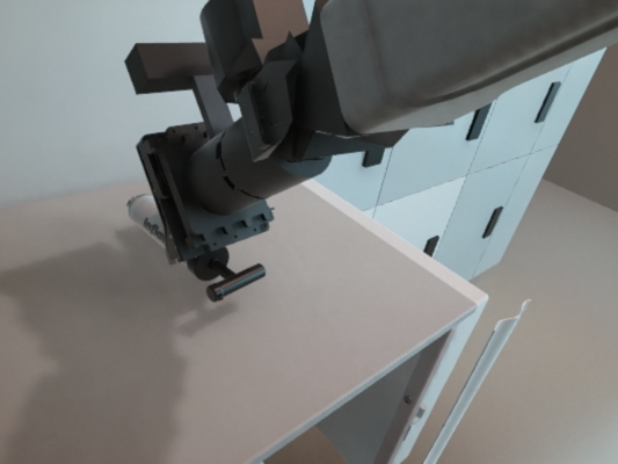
depth at the spot at x=186, y=447 (cm): 29
true distance the air pump at x=205, y=268 to the spot at x=186, y=447 (cm): 15
front-most of the air pump at x=205, y=268, the spot at x=109, y=27: air pump at x=205, y=268
camera-nearest of the spot at x=150, y=80 and the spot at x=266, y=209: spot at x=150, y=80
distance camera to the spot at x=326, y=283 (cm): 46
the spot at x=116, y=451/the spot at x=612, y=383 farther from lens: spot at x=612, y=383
direct distance the spot at x=116, y=451–the spot at x=150, y=80 (cm): 25
d(the spot at x=266, y=209, the spot at x=326, y=283) (cm): 13
